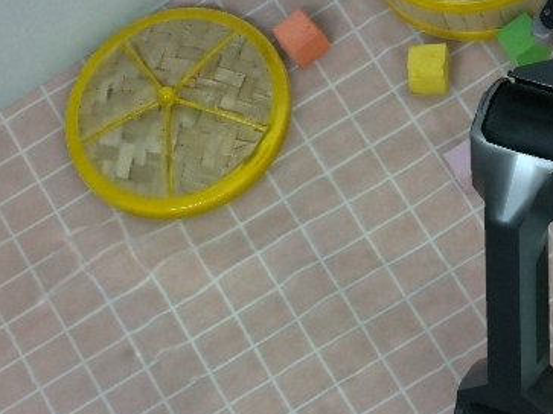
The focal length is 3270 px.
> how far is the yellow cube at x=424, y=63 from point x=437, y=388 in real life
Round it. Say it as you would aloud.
One foot.
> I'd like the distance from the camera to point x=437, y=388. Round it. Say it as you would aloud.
Ten feet.
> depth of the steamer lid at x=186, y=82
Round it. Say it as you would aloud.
Ten feet.
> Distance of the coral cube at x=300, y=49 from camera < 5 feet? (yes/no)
No.
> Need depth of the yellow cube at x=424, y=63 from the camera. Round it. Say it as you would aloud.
Ten feet.
